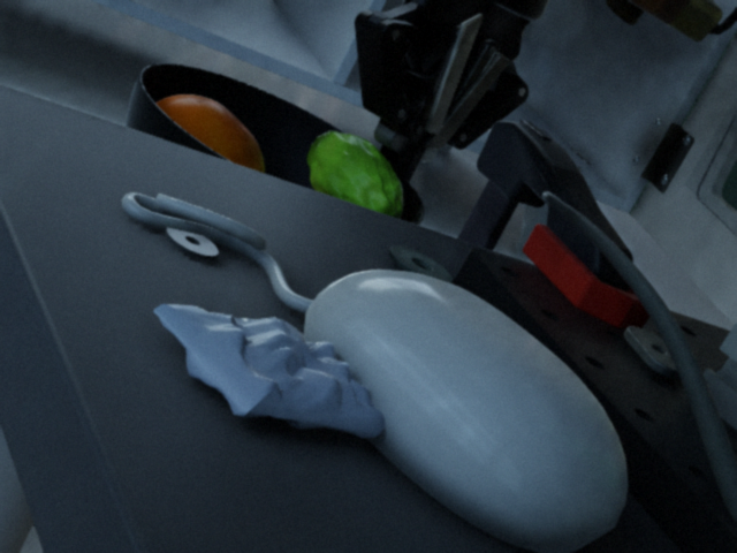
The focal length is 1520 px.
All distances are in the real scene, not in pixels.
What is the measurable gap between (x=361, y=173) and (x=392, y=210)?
0.086 ft

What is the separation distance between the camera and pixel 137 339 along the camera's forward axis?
0.314m

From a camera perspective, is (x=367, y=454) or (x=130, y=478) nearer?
(x=130, y=478)

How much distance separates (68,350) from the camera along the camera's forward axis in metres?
0.294

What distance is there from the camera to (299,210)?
449 mm

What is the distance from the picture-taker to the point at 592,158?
1153mm

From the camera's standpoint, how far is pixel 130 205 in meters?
0.372

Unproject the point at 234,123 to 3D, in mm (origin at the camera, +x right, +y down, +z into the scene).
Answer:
(-70, -80, 800)

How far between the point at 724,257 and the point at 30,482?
2.519 feet

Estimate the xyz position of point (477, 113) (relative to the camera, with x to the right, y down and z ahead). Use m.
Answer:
(0.063, -0.095, 0.886)

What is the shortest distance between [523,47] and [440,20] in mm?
478

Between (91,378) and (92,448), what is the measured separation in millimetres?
24

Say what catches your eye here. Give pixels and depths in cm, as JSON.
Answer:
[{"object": "white mouse", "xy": [525, 489], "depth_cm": 30.5}, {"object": "grey washer", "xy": [198, 248], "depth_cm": 37.2}]

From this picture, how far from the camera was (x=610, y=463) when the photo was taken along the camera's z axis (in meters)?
0.318

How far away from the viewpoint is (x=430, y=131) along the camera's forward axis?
846mm

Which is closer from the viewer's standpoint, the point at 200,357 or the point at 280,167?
the point at 200,357

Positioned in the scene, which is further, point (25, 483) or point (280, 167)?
point (280, 167)

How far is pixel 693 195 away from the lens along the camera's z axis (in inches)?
41.20
